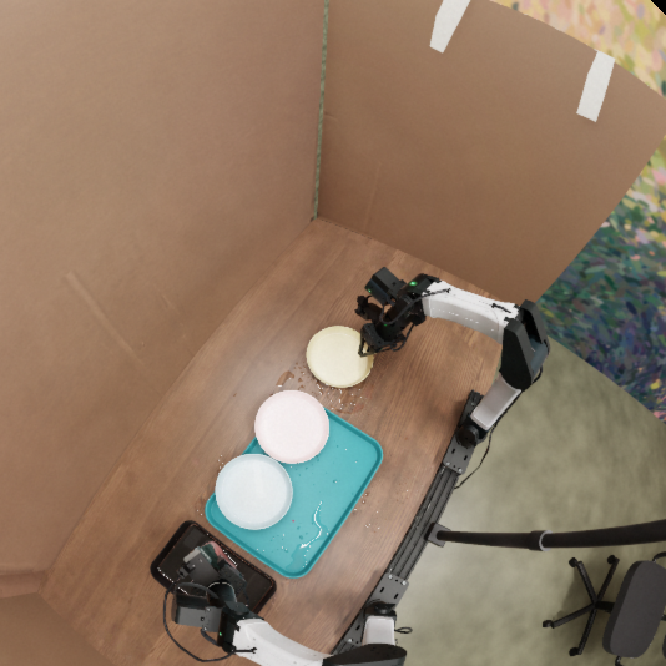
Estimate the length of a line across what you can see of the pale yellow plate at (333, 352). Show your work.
Real size ≈ 18.1 cm
Endpoints: (322, 329), (353, 385)
Size in pixels = √((353 - 322)² + (385 - 329)²) = 64 px
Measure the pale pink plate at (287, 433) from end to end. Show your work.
Real size ≈ 18.3 cm
Endpoints: (265, 400), (317, 452)
Size in pixels = √((317 - 265)² + (452 - 400)²) = 74 px
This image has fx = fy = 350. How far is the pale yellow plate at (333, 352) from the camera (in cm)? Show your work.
Distance from the camera = focal length × real size / size in pixels = 350 × 18.1 / 64 = 99.0 cm
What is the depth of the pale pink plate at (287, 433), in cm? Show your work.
Distance from the camera = focal length × real size / size in pixels = 350 × 18.3 / 74 = 86.6 cm
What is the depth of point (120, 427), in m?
0.773
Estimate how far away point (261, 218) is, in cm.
88.0
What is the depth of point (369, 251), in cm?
112.7
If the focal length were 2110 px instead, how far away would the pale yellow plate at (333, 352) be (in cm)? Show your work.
Distance from the camera = focal length × real size / size in pixels = 2110 × 18.1 / 64 = 596.7 cm
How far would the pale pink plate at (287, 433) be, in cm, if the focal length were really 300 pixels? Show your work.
Distance from the camera = focal length × real size / size in pixels = 300 × 18.3 / 74 = 74.2 cm
